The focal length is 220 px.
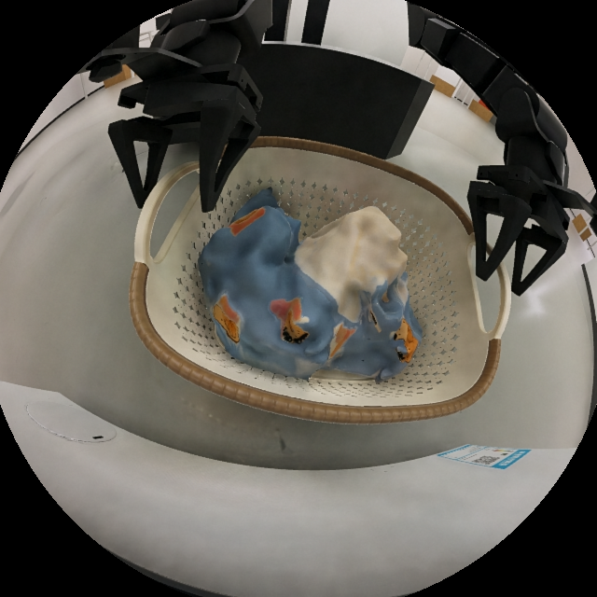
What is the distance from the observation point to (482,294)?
0.337 metres

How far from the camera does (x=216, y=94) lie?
7.8 centimetres

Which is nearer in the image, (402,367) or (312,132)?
(402,367)

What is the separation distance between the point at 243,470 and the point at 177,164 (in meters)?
0.552

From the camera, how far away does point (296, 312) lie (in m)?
0.176

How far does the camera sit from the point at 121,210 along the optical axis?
0.310 m

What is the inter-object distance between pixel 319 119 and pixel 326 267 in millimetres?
339

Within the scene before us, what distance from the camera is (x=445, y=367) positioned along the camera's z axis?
17.2 cm

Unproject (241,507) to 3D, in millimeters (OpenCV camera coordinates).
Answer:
(-37, 134, 90)

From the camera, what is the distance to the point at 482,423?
0.782 ft

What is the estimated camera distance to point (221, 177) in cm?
13.7

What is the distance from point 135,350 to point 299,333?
0.748ft

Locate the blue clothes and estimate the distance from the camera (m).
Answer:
(247, 295), 0.184 m

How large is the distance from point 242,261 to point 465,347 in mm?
216

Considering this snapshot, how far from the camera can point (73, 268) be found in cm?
25.3

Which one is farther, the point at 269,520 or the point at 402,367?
the point at 402,367

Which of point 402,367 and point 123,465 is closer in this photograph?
point 123,465

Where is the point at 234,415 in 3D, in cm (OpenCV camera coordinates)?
(-7.4, 13.6, 22.1)
